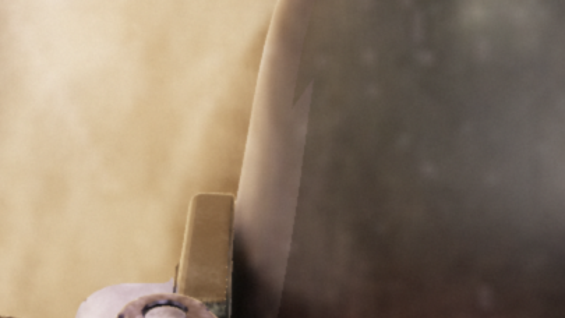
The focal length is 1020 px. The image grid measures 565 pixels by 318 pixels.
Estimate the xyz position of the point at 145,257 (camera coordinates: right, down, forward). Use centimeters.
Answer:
(-2.4, 1.8, 18.2)

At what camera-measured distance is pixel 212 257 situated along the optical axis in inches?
5.43

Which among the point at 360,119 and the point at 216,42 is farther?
the point at 216,42

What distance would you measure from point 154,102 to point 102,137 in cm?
1.1

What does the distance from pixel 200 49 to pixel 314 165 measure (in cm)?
4.7

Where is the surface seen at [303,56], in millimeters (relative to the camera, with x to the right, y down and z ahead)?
(3, -13, 132)

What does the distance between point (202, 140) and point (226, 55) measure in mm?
16

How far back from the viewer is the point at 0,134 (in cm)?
17.3

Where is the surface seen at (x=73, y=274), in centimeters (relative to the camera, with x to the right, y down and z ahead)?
(-3.7, 2.1, 18.3)

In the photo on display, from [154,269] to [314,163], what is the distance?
0.062 m

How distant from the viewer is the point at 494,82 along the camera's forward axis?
12.5 cm

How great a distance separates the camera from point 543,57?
0.125m

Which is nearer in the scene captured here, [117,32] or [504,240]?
[504,240]

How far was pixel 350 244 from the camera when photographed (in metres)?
0.128

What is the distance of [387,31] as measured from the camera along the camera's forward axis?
0.127 metres

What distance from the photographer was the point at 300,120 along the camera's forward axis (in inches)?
5.17

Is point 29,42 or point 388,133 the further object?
point 29,42

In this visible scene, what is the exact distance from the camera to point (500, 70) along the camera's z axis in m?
0.125

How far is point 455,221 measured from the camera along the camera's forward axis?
12.6 centimetres

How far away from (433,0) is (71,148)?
0.245 feet
